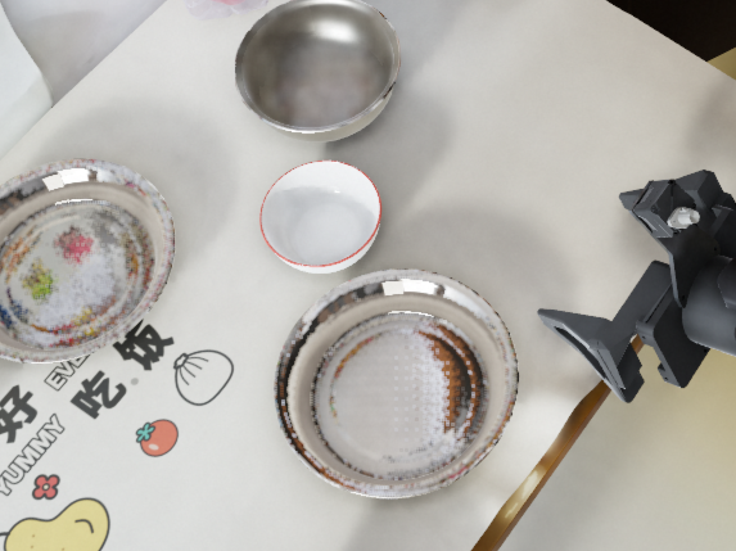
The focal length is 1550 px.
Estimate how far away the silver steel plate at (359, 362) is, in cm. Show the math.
Actual size ≈ 16.1 cm
Edge pixels: (273, 383), (518, 383)
Apparent size = 518 - 273 = 245 px
Distance = focal length * actual size / apparent size = 1550 * 16.1 / 245 = 101.9 cm
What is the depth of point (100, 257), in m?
1.105
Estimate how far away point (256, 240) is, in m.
1.106
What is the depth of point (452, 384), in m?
1.032
